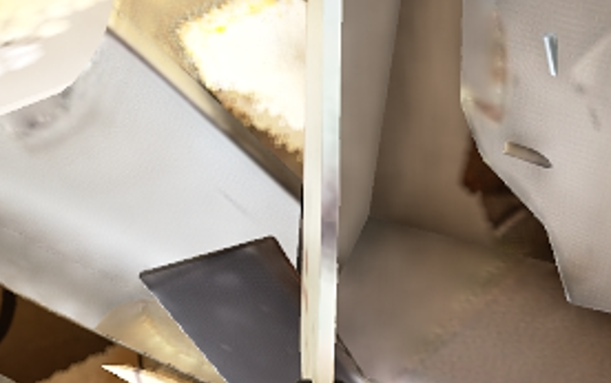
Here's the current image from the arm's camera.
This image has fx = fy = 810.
How long would a straight line from the long gold strip at pixel (43, 339) to the spot at pixel (412, 308) be, in mm?
148 mm

Say the depth of the spot at pixel (558, 147). I need it in mm.
192 mm

Say how far the spot at pixel (47, 333) is from the spot at pixel (67, 355). I need it in mm.
11 mm

